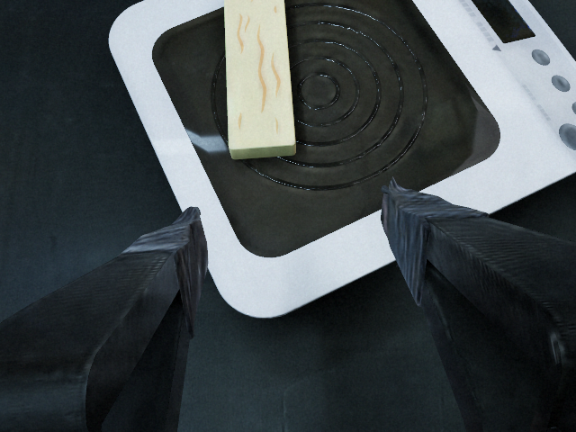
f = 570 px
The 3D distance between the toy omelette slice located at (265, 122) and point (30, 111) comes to 12.9 cm.
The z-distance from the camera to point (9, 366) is 7.6 cm.
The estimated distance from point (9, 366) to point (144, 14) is 20.8 cm.
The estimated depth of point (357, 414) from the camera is 22.5 cm.
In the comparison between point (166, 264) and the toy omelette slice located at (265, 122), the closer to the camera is point (166, 264).
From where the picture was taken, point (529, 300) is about 7.9 cm away.
